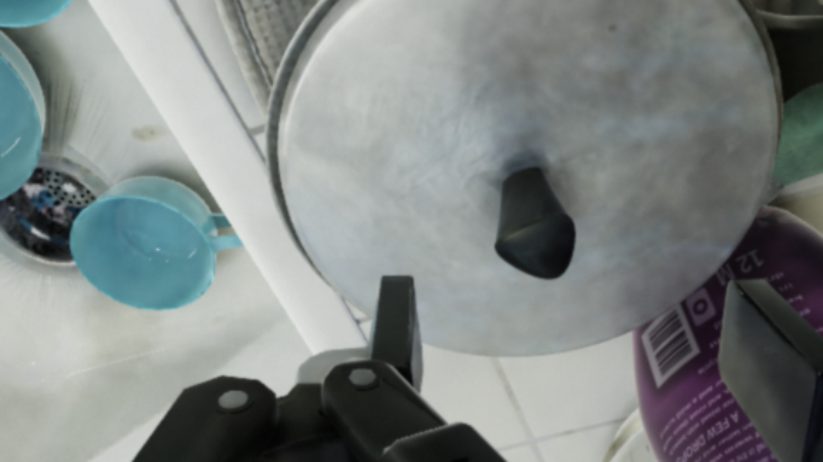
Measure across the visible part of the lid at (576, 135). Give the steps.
True size ≈ 15.0 cm
Edges: (278, 135), (777, 135)
Size in the image = 777 - 278 = 499 px
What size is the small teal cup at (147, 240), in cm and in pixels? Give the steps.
True size ≈ 9.9 cm
Edges: (96, 199), (207, 289)
Size in the image = sqrt((207 - 96)^2 + (289 - 199)^2) = 143 px
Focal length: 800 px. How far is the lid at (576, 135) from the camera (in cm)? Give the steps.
Depth = focal length * true size / size in the image = 800 * 15.0 / 499 = 24.0 cm
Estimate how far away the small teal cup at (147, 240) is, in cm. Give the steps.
Depth = focal length * true size / size in the image = 800 * 9.9 / 143 = 55.4 cm
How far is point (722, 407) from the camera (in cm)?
28.0
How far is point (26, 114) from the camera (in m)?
0.548
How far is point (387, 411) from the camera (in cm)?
11.0
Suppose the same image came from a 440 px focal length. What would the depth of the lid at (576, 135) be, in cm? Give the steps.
Depth = focal length * true size / size in the image = 440 * 15.0 / 499 = 13.2 cm
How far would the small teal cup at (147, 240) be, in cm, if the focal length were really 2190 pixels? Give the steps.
Depth = focal length * true size / size in the image = 2190 * 9.9 / 143 = 151.6 cm
